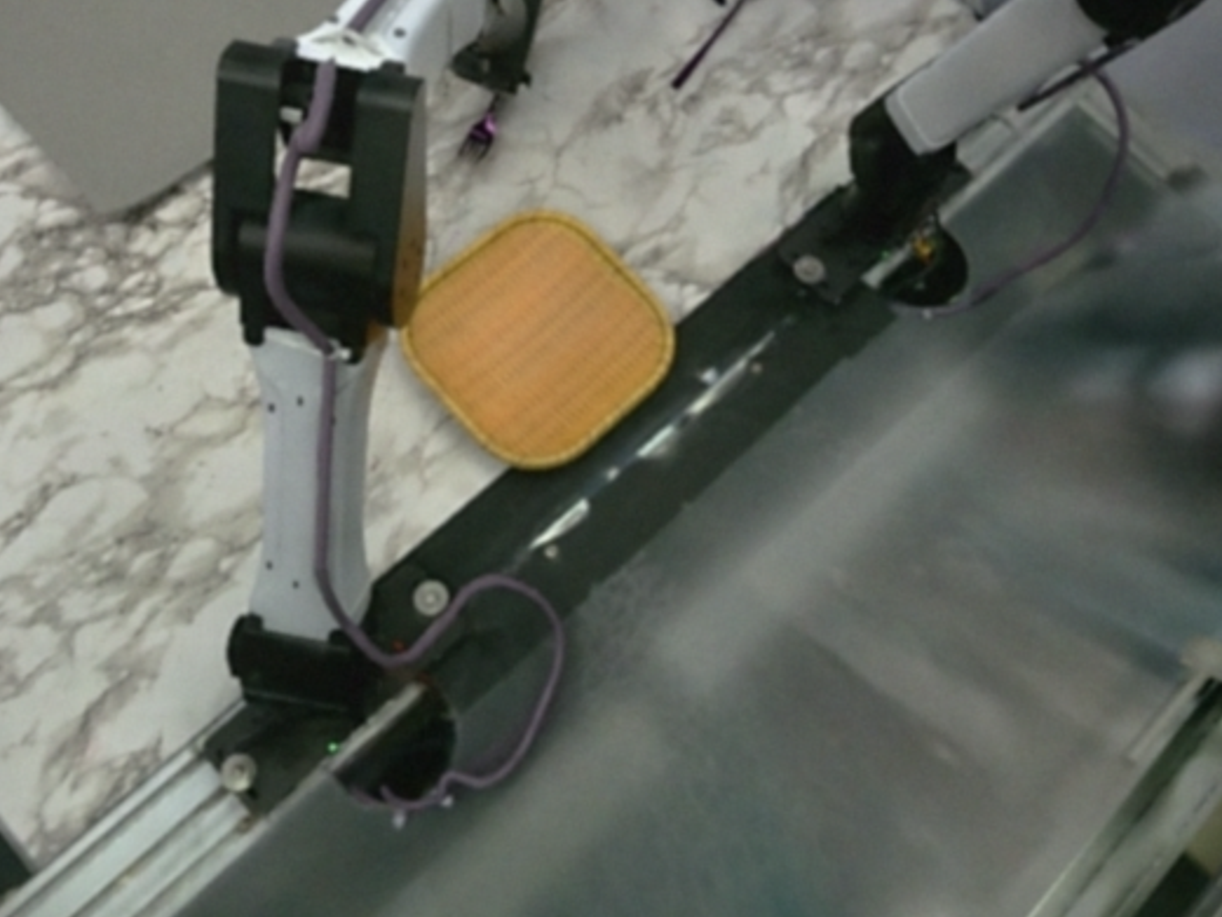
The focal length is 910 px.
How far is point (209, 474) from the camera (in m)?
0.737
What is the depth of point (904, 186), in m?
0.749
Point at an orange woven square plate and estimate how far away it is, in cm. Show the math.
Position in the image: (528, 296)
Opposite edges: (461, 251), (613, 424)
Apparent span = sqrt((613 - 461)**2 + (424 - 251)**2) = 230 px
True span ~ 20.0 cm
Distance from the camera = focal length * true span / apparent span = 910 * 20.0 / 230 = 79.1 cm
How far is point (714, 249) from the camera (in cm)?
83.0
